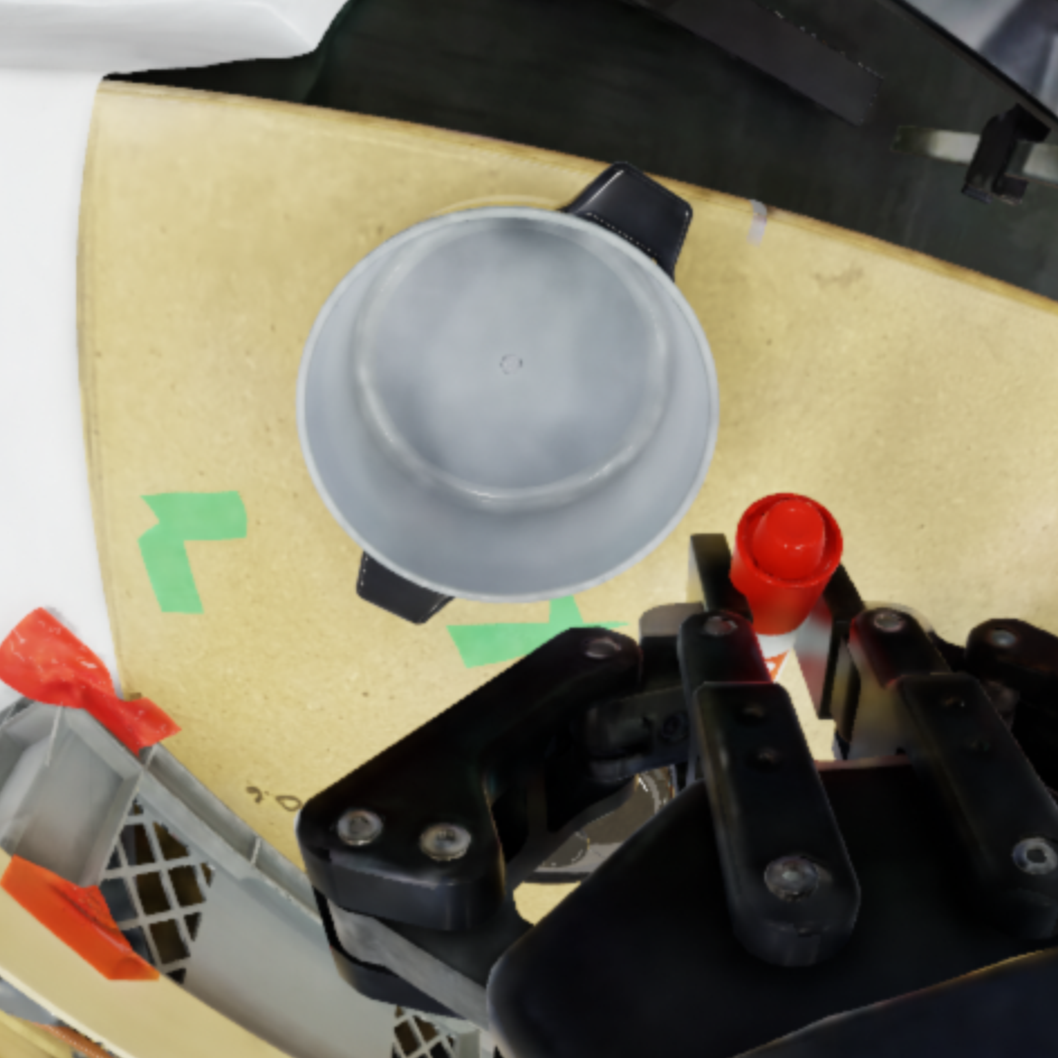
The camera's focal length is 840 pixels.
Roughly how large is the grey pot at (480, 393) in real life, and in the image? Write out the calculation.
Actual span ≈ 12.5 cm
Edges: (303, 453), (710, 348)
Apparent span = sqrt((710 - 303)^2 + (453 - 348)^2) = 420 px
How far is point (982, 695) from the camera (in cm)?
9.8
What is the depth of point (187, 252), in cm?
26.4
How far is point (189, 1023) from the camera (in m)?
0.262
